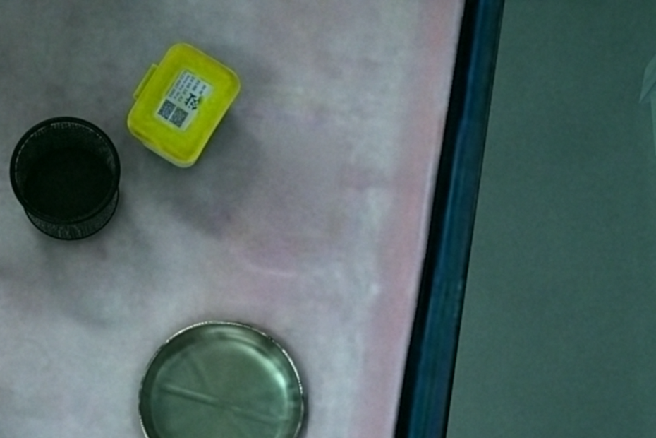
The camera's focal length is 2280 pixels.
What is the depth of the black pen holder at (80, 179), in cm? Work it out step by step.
Actual size ≈ 8.9 cm
Edge pixels: (9, 178), (119, 178)
Apparent size = 119 - 9 = 110 px
Distance = focal length × actual size / apparent size = 2280 × 8.9 / 110 = 184.5 cm
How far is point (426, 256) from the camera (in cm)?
194.4
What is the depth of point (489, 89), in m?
1.975
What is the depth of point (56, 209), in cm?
194.1
